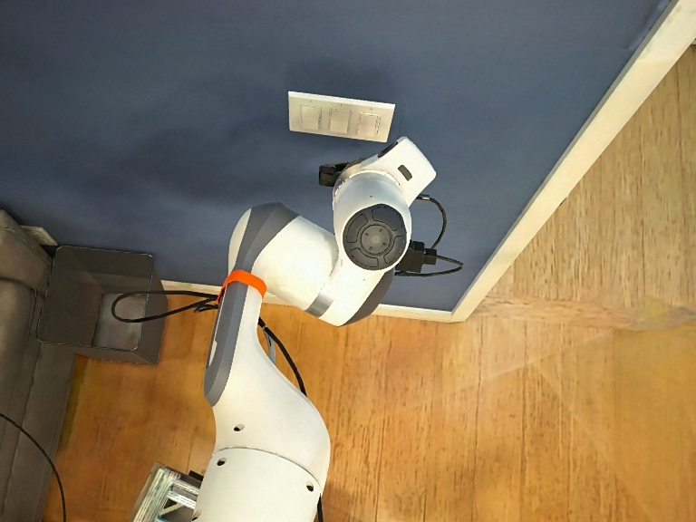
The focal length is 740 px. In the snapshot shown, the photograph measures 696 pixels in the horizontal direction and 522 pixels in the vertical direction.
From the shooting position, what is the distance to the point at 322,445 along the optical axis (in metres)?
0.69

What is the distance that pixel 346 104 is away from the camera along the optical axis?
1.12 metres

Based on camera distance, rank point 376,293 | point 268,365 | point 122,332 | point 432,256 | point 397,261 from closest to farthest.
point 268,365 < point 397,261 < point 376,293 < point 432,256 < point 122,332

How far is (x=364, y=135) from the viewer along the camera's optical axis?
119.1cm

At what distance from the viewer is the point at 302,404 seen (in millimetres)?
699

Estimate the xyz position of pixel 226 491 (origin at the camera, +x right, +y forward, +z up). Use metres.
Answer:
(-0.105, 0.633, -0.198)

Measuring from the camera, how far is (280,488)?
63.7cm

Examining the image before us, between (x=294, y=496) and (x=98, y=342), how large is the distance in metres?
1.70

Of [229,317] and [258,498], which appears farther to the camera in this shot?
[229,317]

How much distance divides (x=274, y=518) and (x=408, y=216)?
0.34m

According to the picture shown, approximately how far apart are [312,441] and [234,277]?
194 millimetres

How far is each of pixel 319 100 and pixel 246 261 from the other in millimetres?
414

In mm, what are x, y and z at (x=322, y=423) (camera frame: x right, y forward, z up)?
(-25, 704, -156)

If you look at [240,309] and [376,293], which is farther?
[376,293]

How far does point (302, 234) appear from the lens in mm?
819

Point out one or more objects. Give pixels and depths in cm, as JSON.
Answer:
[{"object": "wall light switch", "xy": [384, 126], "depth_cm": 116.8}]

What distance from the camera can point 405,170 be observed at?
0.89 meters

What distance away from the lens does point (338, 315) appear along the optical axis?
83.8 cm
